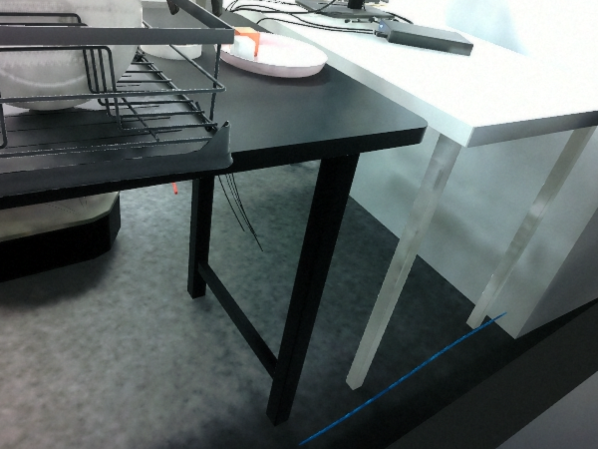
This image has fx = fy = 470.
The flat dark grey box at 423,39 is farther from the camera than the pale pink plate at 273,51 by 9.1 inches.
The spot at 78,219 is farther from the camera than the spot at 113,108 by 29.3 inches.
The spot at 81,242 is farther from the camera than the black dish rack at 47,30 by 37.7 inches.
From the viewpoint of this photo, the spot at 302,121 is 23.2 inches away.
From the camera's viewpoint, the closer of the spot at 255,142 and the spot at 213,40 is the spot at 213,40.
